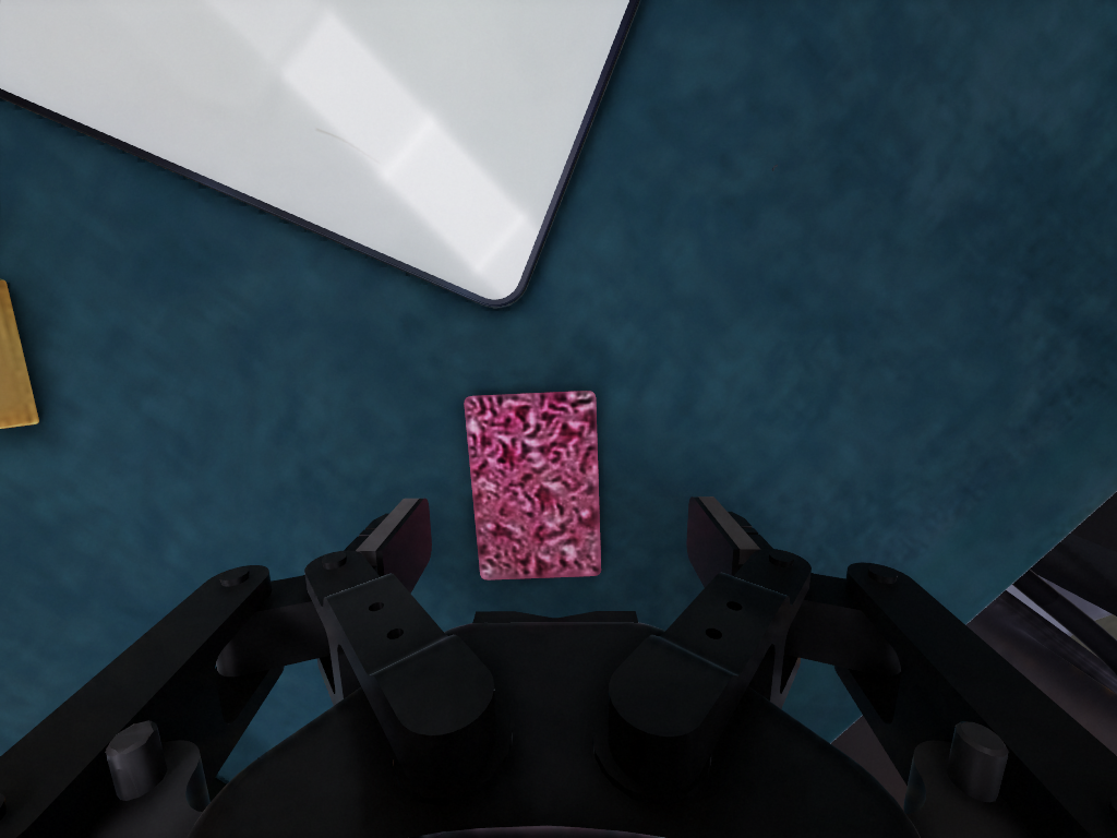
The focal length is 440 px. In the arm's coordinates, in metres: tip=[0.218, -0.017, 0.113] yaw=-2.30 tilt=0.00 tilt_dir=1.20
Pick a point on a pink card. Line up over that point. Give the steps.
Pink card: pixel (542, 461)
Spot straight below the gripper: (559, 473)
Offset right in the picture ≈ -0.007 m
Offset up in the picture ≈ 0.007 m
Picture right, in the arm's axes = (cos(yaw), sin(yaw)) = (cos(-2.30), sin(-2.30)) = (-0.666, -0.746)
Picture up, in the arm's axes = (-sin(yaw), cos(yaw)) = (0.746, -0.666)
Move = offset right × picture right + offset up × picture up = -0.007 × (-0.666, -0.746) + 0.007 × (0.746, -0.666) = (0.010, 0.001) m
New position = tip + move = (0.218, -0.017) + (0.010, 0.001) = (0.228, -0.016) m
Distance to move = √(0.010² + 0.001²) = 0.010 m
Lined up to begin with (within 0.02 m)? 0.010 < 0.02, so yes
